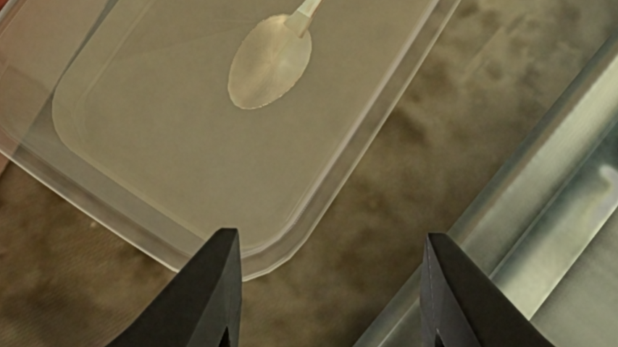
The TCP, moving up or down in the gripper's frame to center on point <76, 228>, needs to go 3.1 inches down.
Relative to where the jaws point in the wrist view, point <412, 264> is 3.2 inches down.
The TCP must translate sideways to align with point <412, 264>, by 1.1 inches right.
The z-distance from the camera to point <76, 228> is 9.2 inches.
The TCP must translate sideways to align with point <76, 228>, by 3.2 inches left.
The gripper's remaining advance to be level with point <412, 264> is 3.3 inches.
